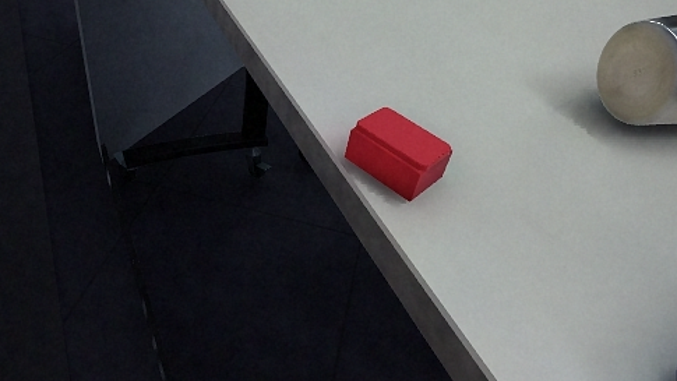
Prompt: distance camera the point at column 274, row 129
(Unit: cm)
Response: About 149.7 cm

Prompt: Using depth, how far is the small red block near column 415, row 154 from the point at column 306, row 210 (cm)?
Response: About 110.9 cm

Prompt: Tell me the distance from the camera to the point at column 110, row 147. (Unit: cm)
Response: About 126.2 cm

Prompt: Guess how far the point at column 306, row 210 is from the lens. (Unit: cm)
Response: About 127.6 cm

